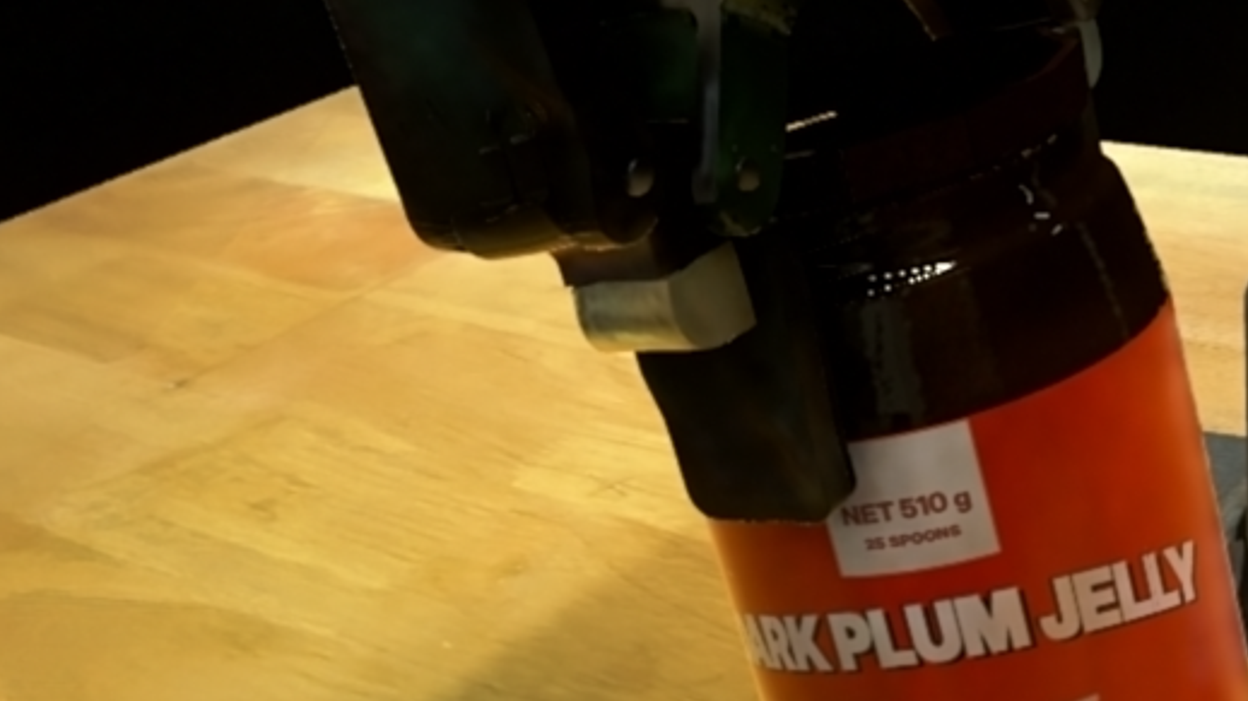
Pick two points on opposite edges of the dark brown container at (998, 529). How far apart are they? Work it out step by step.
True span: about 6.8 cm
Endpoints: (727, 589), (1214, 482)
Span in the image = sqrt((1214 - 727)^2 + (589 - 482)^2) = 499 px
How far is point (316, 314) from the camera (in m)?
0.627
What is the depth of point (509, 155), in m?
0.186
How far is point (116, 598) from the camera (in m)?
0.464
